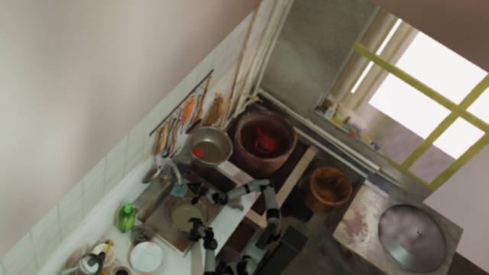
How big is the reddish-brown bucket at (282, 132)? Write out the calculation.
Physical size ~ 53.7 cm
Opposite edges: (265, 110), (265, 175)
Size in pixels = 175 - 110 = 65 px
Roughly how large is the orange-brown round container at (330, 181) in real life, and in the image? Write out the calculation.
Physical size ~ 41.3 cm
Opposite edges: (305, 204), (345, 174)
Size in pixels = sqrt((345 - 305)**2 + (204 - 174)**2) = 50 px
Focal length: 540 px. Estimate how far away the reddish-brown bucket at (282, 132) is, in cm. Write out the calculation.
Depth = focal length * physical size / size in pixels = 540 * 53.7 / 65 = 446.1 cm
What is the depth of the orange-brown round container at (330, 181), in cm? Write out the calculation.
Depth = focal length * physical size / size in pixels = 540 * 41.3 / 50 = 446.0 cm
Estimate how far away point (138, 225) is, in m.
3.202
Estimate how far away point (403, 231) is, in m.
4.143
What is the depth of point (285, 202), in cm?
446.5
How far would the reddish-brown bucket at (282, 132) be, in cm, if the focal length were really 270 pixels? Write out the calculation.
Depth = focal length * physical size / size in pixels = 270 * 53.7 / 65 = 223.1 cm
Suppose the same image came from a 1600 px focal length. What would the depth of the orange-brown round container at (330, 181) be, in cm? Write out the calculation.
Depth = focal length * physical size / size in pixels = 1600 * 41.3 / 50 = 1321.6 cm
